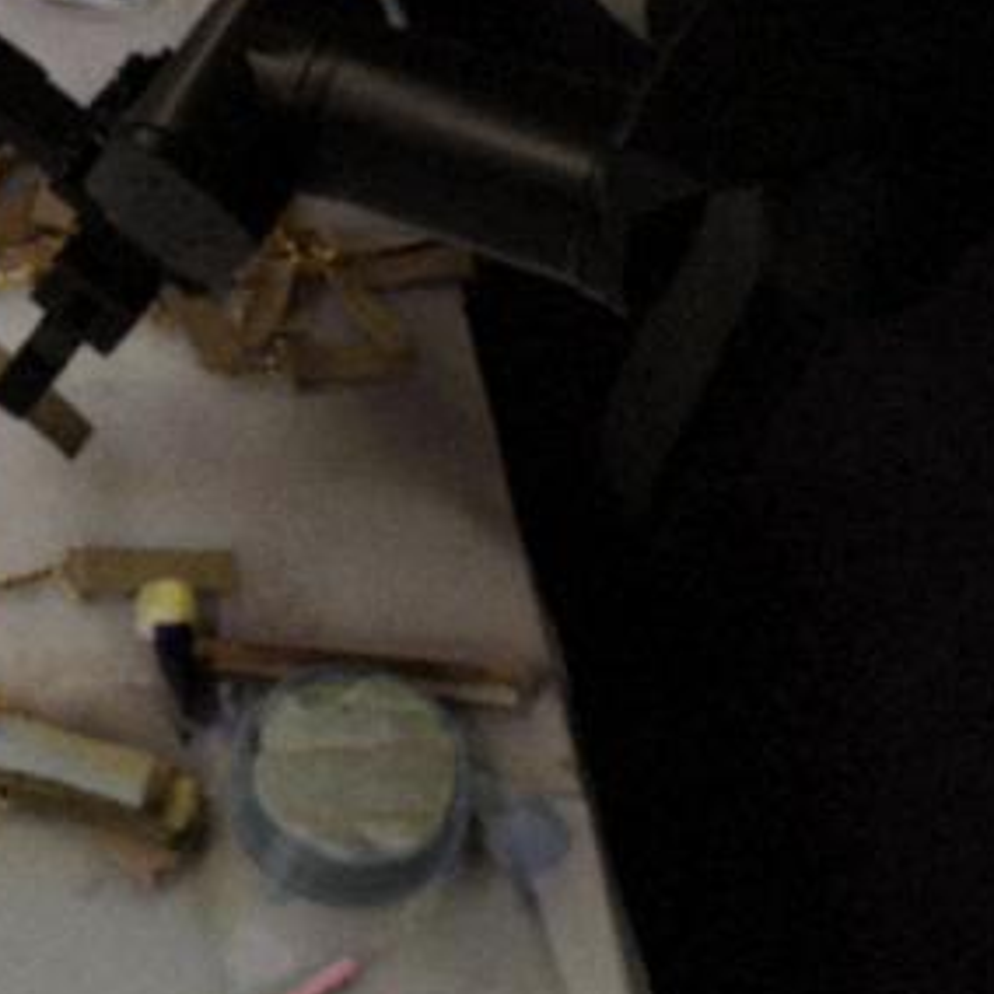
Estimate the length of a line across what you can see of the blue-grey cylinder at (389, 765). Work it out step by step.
True size ≈ 13.5 cm
Opposite edges: (377, 668), (407, 895)
Size in the image = √((407 - 377)² + (895 - 668)²) = 229 px
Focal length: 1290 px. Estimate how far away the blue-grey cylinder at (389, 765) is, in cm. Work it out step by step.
Depth = focal length · true size / size in the image = 1290 · 13.5 / 229 = 76.0 cm
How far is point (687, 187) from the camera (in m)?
0.415
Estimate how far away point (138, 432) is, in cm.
94.0
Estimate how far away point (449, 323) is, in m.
1.062
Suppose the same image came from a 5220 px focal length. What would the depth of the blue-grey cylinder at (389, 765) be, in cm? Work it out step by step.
Depth = focal length · true size / size in the image = 5220 · 13.5 / 229 = 307.7 cm
